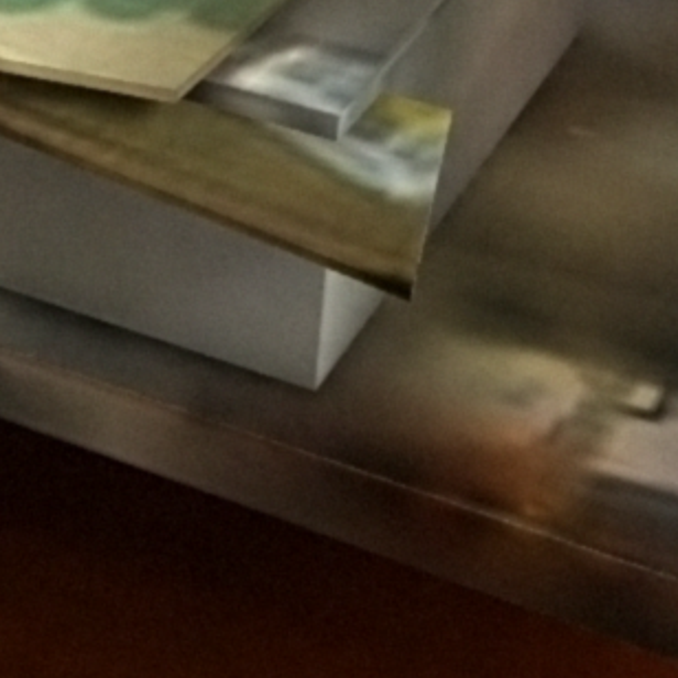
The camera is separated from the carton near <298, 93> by 58.1 cm.
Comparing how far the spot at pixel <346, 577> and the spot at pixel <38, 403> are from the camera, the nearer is the spot at pixel <38, 403>.
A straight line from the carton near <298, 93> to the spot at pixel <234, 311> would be 9.3 cm long.
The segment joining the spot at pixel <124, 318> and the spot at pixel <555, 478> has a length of 17.0 cm.
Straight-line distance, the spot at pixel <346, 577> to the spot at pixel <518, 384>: 17.5 cm.
